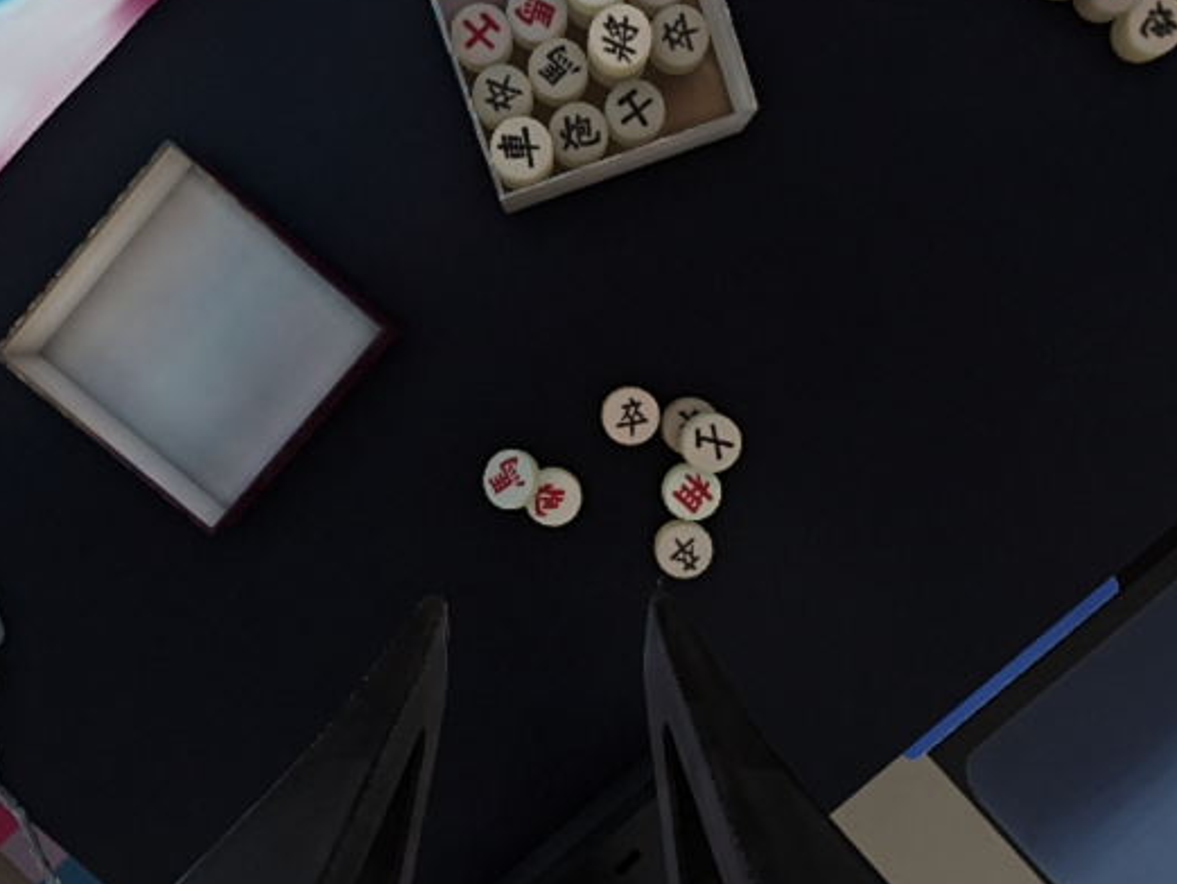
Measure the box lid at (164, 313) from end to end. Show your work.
Actual size ≈ 12.9 cm
Opposite edges: (81, 243), (311, 435)
Size in pixels = √((311 − 81)² + (435 − 243)²) = 300 px
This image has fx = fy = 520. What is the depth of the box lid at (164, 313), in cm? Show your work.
Depth = focal length × actual size ÷ size in pixels = 520 × 12.9 ÷ 300 = 22.4 cm
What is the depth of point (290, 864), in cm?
4.9
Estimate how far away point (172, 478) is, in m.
0.243
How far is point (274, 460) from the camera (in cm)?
23.2
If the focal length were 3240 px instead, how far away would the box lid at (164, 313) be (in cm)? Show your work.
Depth = focal length × actual size ÷ size in pixels = 3240 × 12.9 ÷ 300 = 139.3 cm
